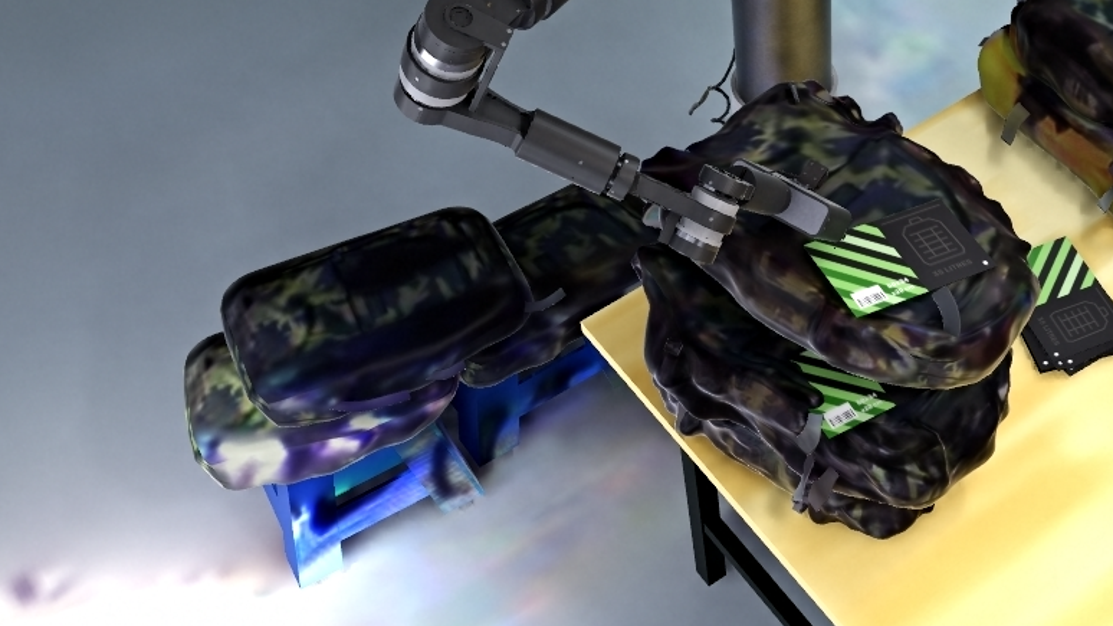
**Compute the real length of the backpack at (417, 328). A rough figure will do.**
0.5 metres, roughly.

**Give me the direct distance from the piled card at (1077, 305) to the backpack at (417, 328). A rough figure will do.**
Just about 1.1 metres.

**Range to the backpack at (417, 328)? A rough figure will do.**
The backpack at (417, 328) sits about 2.9 metres away.

**depth from camera for the piled card at (1077, 305)
A rough figure will do.**
Roughly 2.5 metres.

